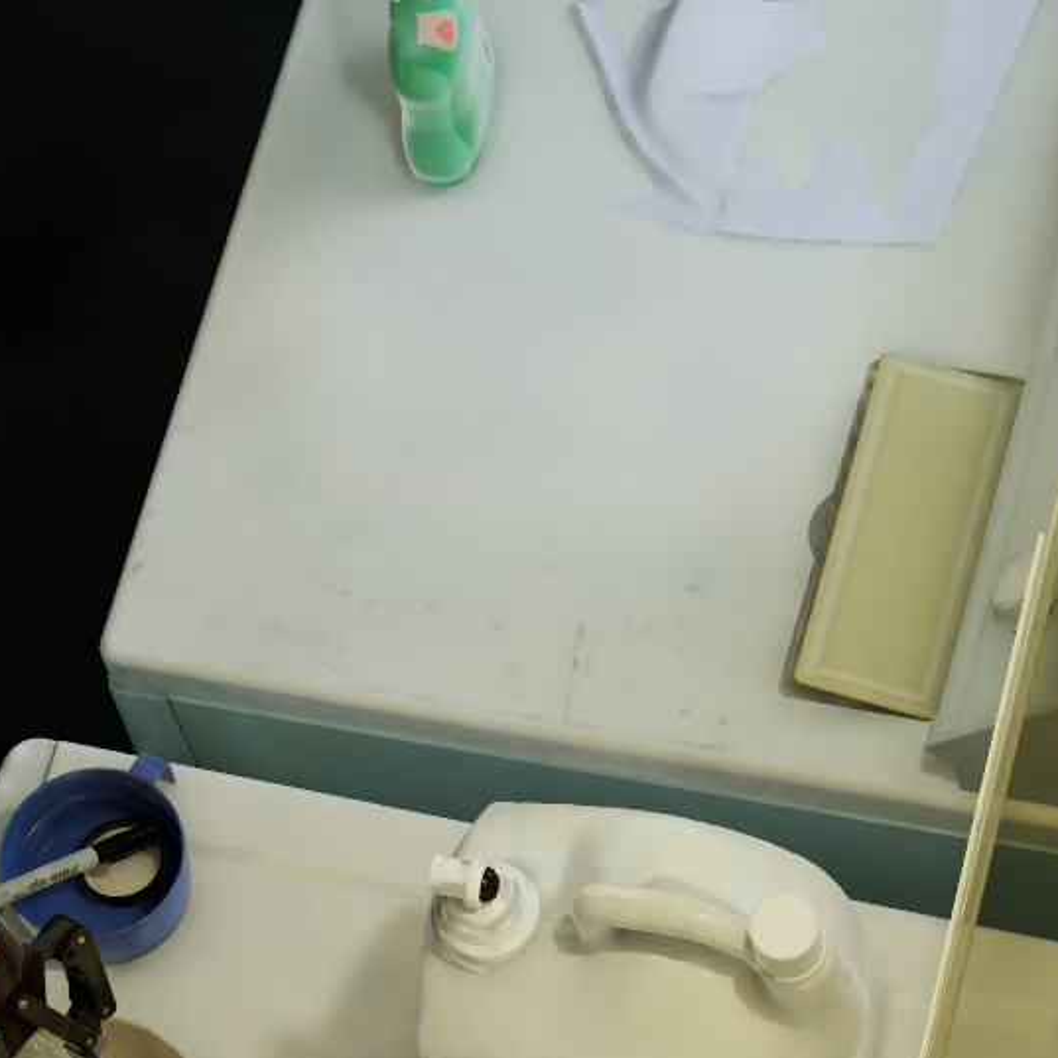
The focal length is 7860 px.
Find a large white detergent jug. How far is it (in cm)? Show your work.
Position in the image: (647, 1051)
Edge pixels: (418, 964), (872, 1049)
Size in the image = √((872 − 418)² + (1049 − 964)²) = 462 px
True size ≈ 25.0 cm
Distance = focal length × true size ÷ size in the image = 7860 × 25.0 ÷ 462 = 425.3 cm
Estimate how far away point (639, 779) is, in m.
4.545
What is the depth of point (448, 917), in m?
4.147
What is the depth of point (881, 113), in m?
4.683
